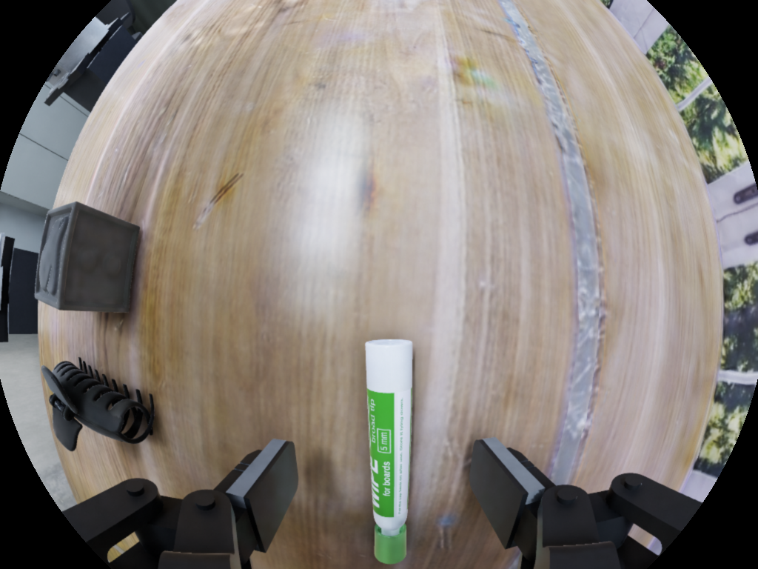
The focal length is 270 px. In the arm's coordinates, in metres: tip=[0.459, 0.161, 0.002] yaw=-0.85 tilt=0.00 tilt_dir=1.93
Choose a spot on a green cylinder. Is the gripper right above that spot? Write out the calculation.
Green cylinder: at (388, 547)
Spot straight below the gripper: (384, 452)
Error right in the image ≈ 0.002 m
Error up in the image ≈ -0.062 m
Image right, in the arm's axes = (cos(yaw), sin(yaw)) = (cos(-0.85), sin(-0.85)) = (0.660, -0.751)
Image up, in the arm's axes = (-sin(yaw), cos(yaw)) = (0.751, 0.660)
Move = error right × image right + error up × image up = 0.002 × (0.660, -0.751) + (-0.062) × (0.751, 0.660) = (-0.045, -0.042) m
Goal = tip + move = (0.459, 0.161) + (-0.045, -0.042) = (0.414, 0.119) m
Distance to move = √((-0.045)² + (-0.042)²) = 0.062 m
Lined up (within 0.02 m)? 0.062 ≥ 0.02, so no
